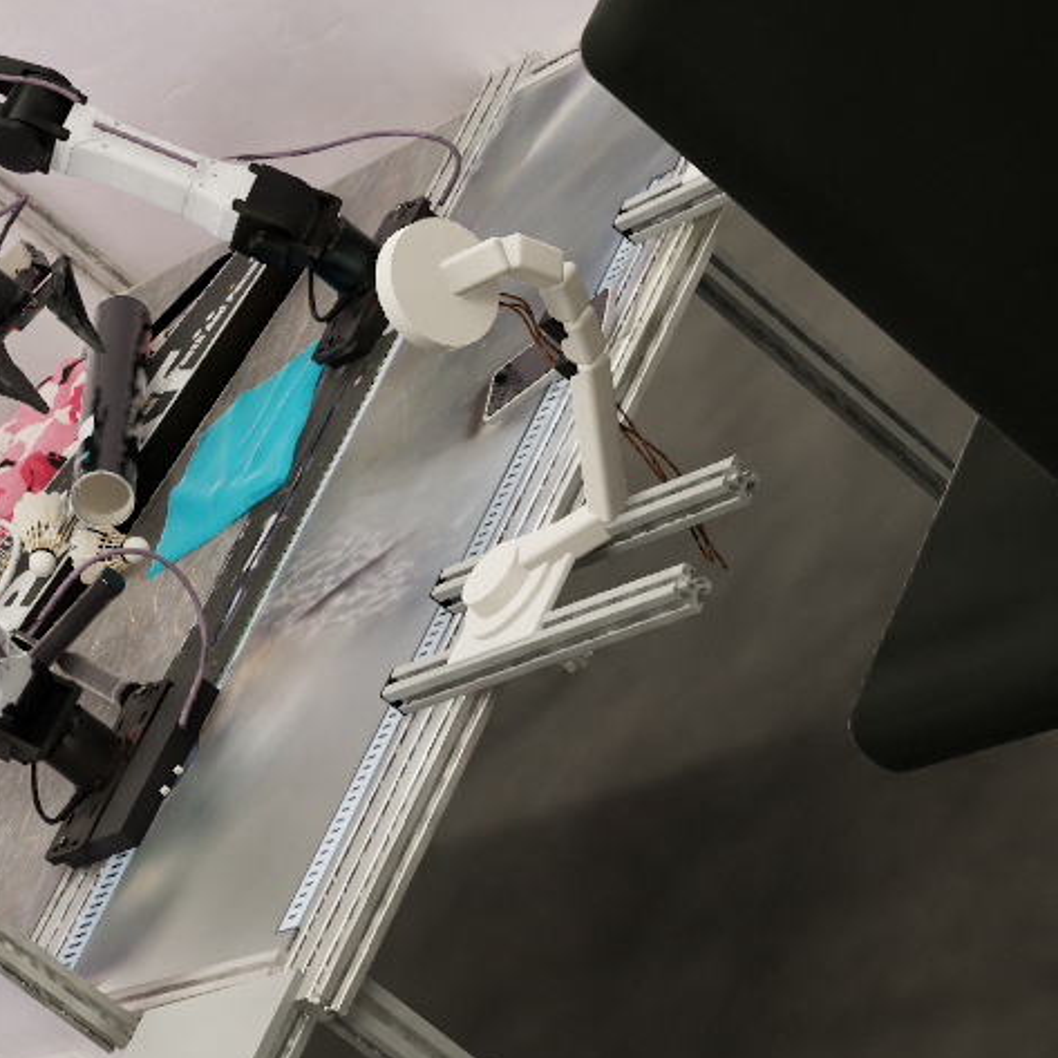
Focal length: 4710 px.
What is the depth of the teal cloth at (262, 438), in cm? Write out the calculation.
True size ≈ 23.4 cm
Edge pixels: (159, 543), (319, 382)
Apparent size = sqrt((319 - 159)^2 + (543 - 382)^2) = 227 px
Depth = focal length * true size / apparent size = 4710 * 23.4 / 227 = 485.5 cm
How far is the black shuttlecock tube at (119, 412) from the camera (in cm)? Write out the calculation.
True size ≈ 6.4 cm
Edge pixels: (80, 407), (143, 415)
Apparent size = sqrt((143 - 80)^2 + (415 - 407)^2) = 64 px
Depth = focal length * true size / apparent size = 4710 * 6.4 / 64 = 471.0 cm
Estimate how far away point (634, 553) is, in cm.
579.1
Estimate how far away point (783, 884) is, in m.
4.956
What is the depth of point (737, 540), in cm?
558.4
